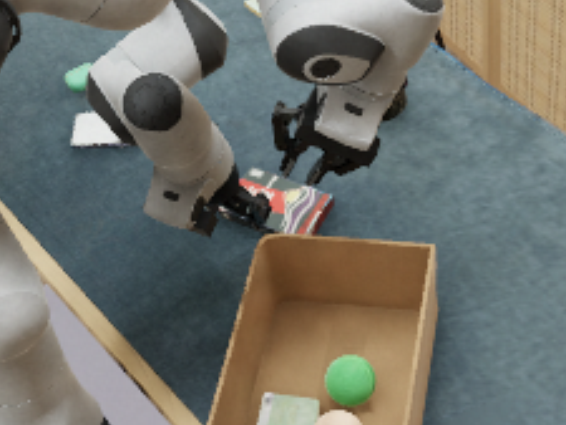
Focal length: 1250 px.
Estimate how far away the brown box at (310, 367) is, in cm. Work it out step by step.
Actual span ≈ 24.6 cm
Edges: (226, 355), (427, 384)
Span in the image = √((427 - 226)² + (384 - 355)²) = 203 px
Depth = focal length × actual span / span in the image = 1250 × 24.6 / 203 = 151.5 cm
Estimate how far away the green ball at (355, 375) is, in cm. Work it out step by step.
Actual span ≈ 6.4 cm
Edges: (332, 399), (369, 362)
Span in the image = √((369 - 332)² + (399 - 362)²) = 52 px
Depth = focal length × actual span / span in the image = 1250 × 6.4 / 52 = 153.8 cm
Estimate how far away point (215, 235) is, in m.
1.772
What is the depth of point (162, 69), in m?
1.469
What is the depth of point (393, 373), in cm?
158.4
